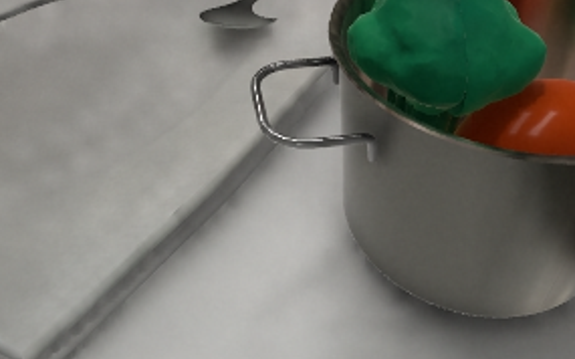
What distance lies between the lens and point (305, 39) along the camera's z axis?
0.218 m

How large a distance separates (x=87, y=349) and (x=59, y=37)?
144 mm

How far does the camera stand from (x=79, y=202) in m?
0.169

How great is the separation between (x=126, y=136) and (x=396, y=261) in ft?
0.367

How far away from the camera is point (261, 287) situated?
15.1 cm

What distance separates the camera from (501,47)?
10.4cm

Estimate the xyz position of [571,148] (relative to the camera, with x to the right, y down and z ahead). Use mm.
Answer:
(64, -7, 101)

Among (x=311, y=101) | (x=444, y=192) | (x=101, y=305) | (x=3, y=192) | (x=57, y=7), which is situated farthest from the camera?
(x=57, y=7)

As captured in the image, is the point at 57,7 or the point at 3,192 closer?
the point at 3,192

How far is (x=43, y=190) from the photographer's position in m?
0.177

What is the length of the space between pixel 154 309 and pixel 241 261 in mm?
26

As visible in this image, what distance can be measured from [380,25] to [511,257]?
0.207 feet

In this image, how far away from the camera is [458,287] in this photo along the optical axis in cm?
12.5

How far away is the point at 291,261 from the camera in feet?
0.511

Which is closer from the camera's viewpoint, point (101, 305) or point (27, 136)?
point (101, 305)

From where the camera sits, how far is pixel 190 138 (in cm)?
18.4

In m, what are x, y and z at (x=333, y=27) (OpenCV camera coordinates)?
(0.012, -0.038, 0.118)
